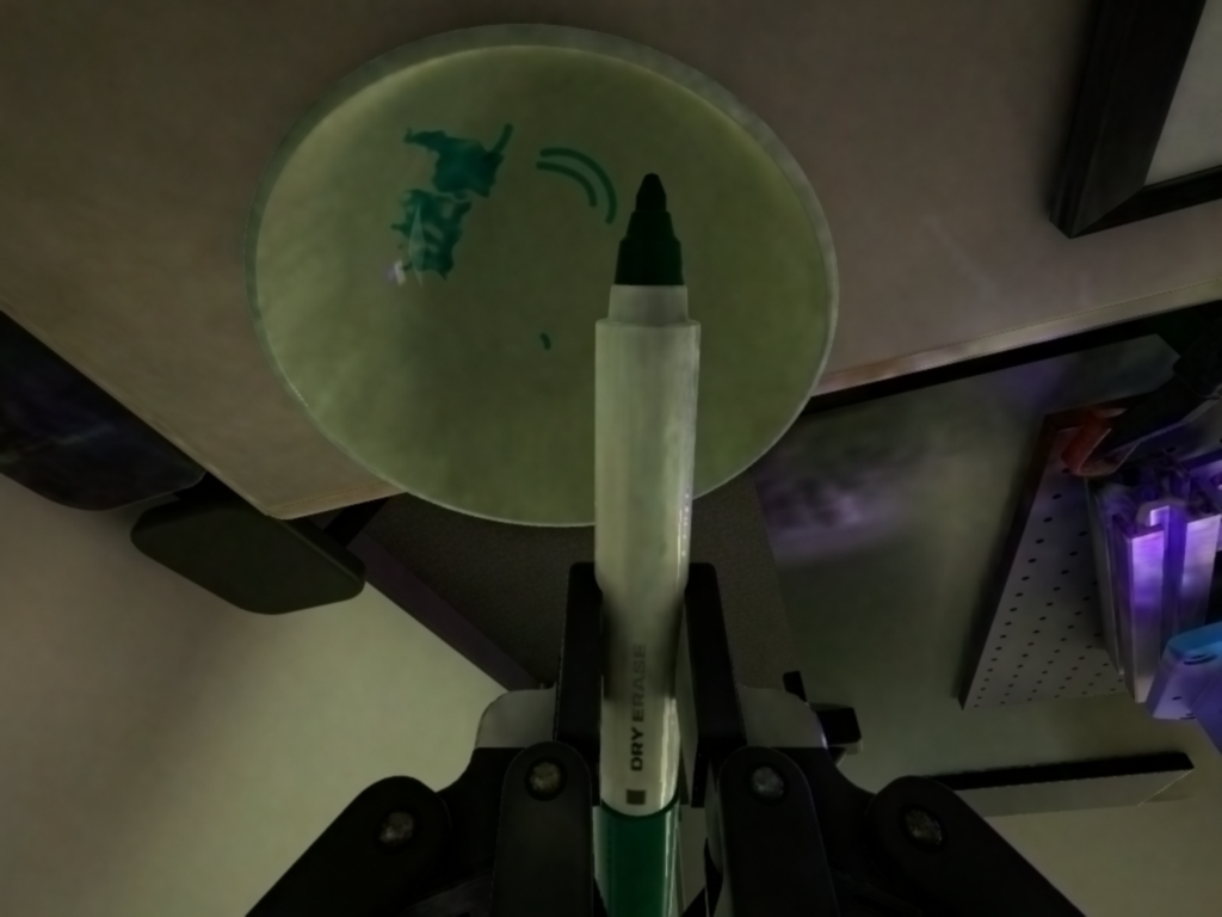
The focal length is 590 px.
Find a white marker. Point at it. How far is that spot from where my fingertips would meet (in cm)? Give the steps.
Where the fingertips would meet: pixel (638, 598), depth ≈ 12.2 cm
White marker: pixel (634, 355), depth ≈ 9.1 cm
Ahead = object depth − fingertip depth = 9.1 − 12.2 = -3.1 cm
Right of the fingertips ≈ -0.2 cm
Down from the fingertips ≈ -4.5 cm
Total distance = √(ahead² + right² + down²) = √((-3.1)² + (-0.2)² + (-4.5)²) = 5.5 cm
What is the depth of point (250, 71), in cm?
17.1
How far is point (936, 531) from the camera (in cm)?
40.1
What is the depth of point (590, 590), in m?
0.108
